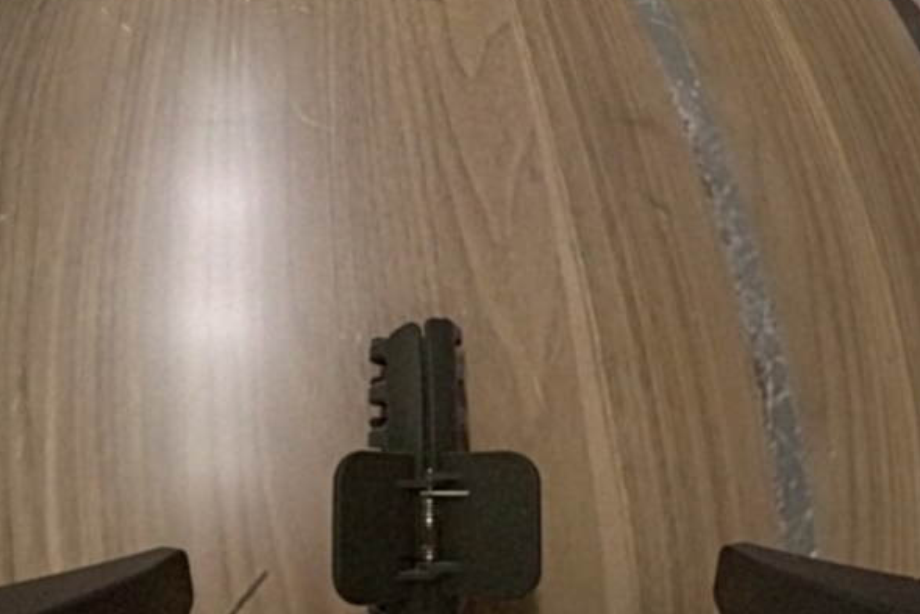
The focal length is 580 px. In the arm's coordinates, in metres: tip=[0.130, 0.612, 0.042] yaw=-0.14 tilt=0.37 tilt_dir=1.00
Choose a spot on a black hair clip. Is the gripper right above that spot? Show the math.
Black hair clip: at (450, 516)
Spot straight below the gripper: (418, 557)
Gap right in the picture ~ 0.007 m
Gap up in the picture ~ 0.010 m
Picture right, in the arm's axes = (cos(yaw), sin(yaw)) = (cos(-0.14), sin(-0.14)) = (0.990, -0.140)
Picture up, in the arm's axes = (-sin(yaw), cos(yaw)) = (0.140, 0.990)
Move = gap right * picture right + gap up * picture up = 0.007 * (0.990, -0.140) + 0.010 * (0.140, 0.990) = (0.008, 0.009) m
Goal = tip + move = (0.130, 0.612) + (0.008, 0.009) = (0.138, 0.621) m
Distance to move = sqrt(0.008**2 + 0.009**2) = 0.012 m
Lined up (within 0.02 m)? 0.012 < 0.02, so yes
